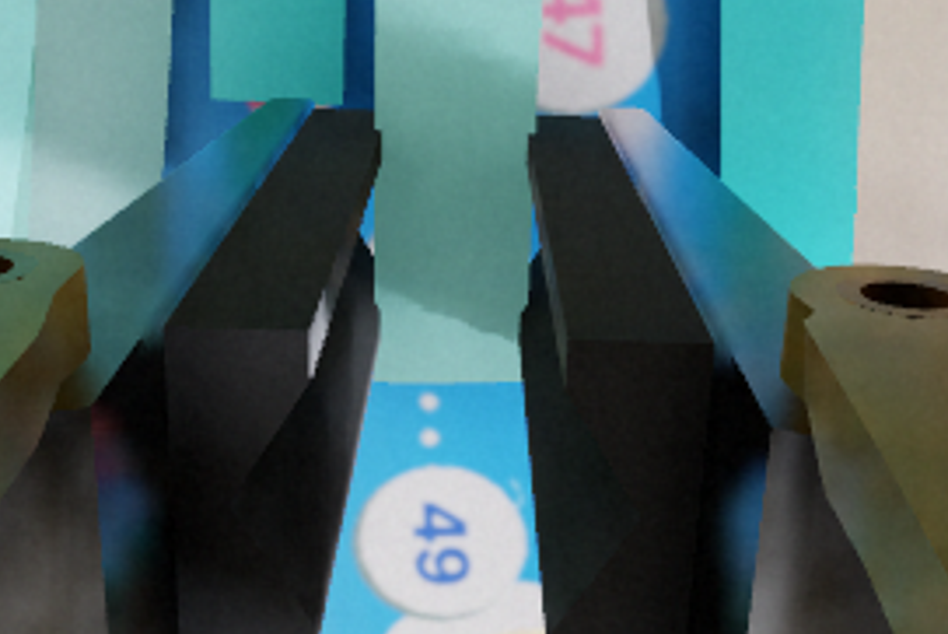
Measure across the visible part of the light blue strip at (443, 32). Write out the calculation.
Actual size ≈ 1.5 cm
Edge pixels: (374, 32), (538, 34)
Apparent size = sqrt((538 - 374)^2 + (34 - 32)^2) = 164 px
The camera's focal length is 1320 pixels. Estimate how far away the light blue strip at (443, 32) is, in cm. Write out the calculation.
Distance from the camera = focal length * actual size / apparent size = 1320 * 1.5 / 164 = 12.1 cm
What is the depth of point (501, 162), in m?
0.121
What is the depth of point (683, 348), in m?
0.067
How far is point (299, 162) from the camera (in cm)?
10.6
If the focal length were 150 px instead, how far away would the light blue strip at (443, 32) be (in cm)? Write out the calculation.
Distance from the camera = focal length * actual size / apparent size = 150 * 1.5 / 164 = 1.4 cm
